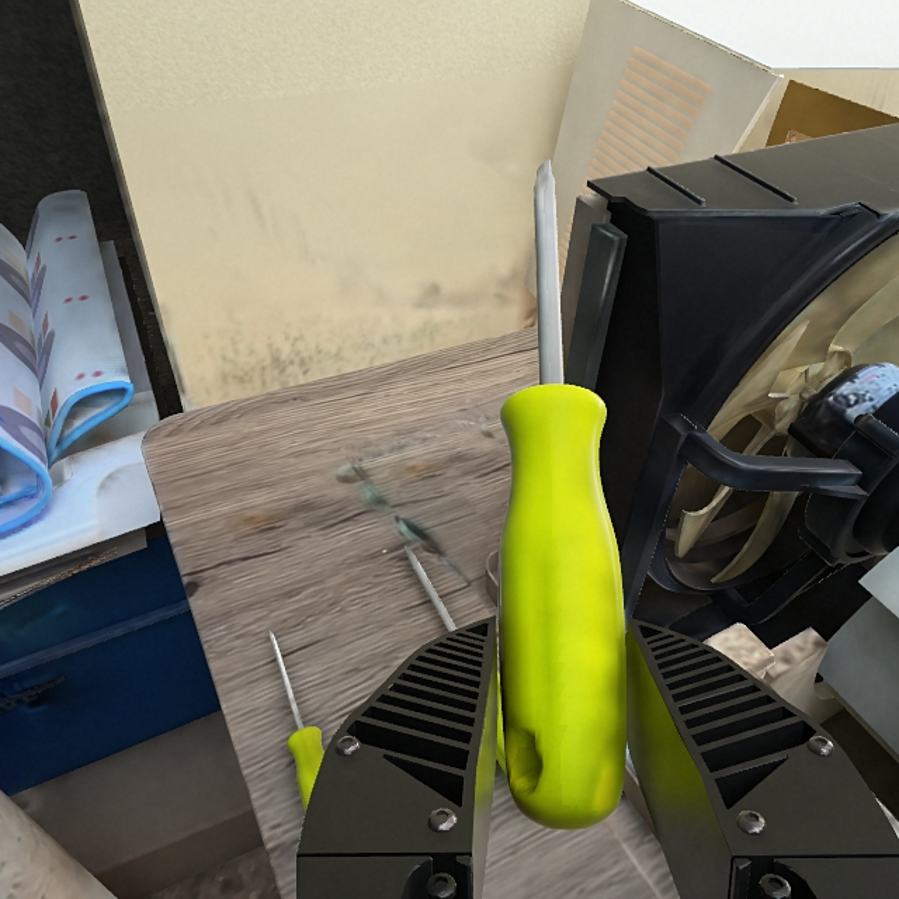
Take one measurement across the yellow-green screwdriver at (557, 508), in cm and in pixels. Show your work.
Real size ≈ 15.6 cm
Endpoints: (546, 160), (568, 829)
Size in the image = √((568 - 546)² + (829 - 160)²) = 669 px
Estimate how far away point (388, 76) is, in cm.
57.8
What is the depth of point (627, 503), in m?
0.355
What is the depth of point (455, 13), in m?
0.577
